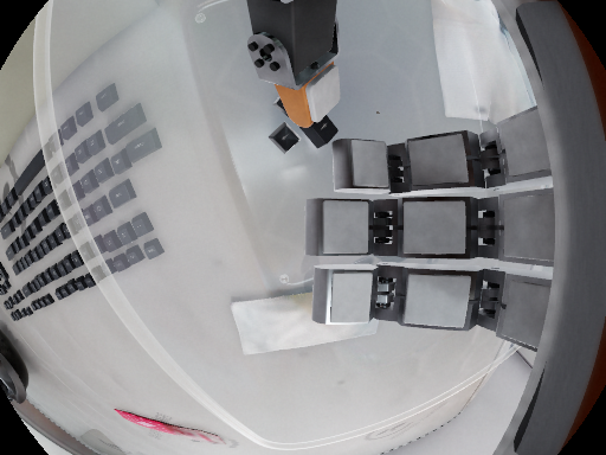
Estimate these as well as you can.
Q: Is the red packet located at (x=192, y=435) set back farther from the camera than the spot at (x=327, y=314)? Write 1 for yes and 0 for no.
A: 1
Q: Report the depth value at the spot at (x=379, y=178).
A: Roughly 12.2 centimeters from the viewpoint.
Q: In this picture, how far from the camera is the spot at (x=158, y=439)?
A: Its depth is about 34.8 centimeters.
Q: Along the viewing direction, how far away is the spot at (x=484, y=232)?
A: Approximately 9.6 centimeters.
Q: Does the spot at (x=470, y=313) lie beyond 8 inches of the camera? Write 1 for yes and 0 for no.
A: 0
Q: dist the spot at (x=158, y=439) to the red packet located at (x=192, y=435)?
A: About 19.0 centimeters.
